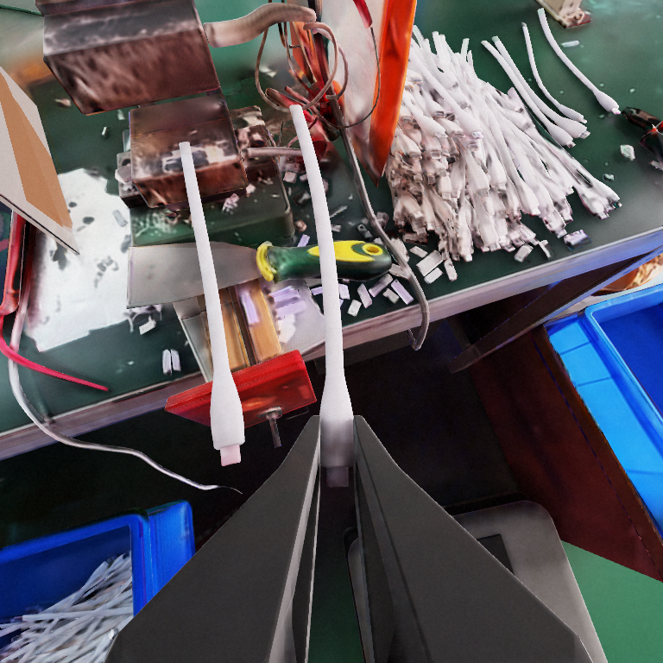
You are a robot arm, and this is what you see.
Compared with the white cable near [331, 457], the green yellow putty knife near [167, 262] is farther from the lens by 0.116 m.
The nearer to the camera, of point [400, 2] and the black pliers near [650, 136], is point [400, 2].
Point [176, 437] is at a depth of 0.935 m.
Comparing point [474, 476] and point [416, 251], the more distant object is point [474, 476].
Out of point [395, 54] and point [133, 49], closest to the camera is point [133, 49].
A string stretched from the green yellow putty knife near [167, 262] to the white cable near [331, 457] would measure 0.189 m.
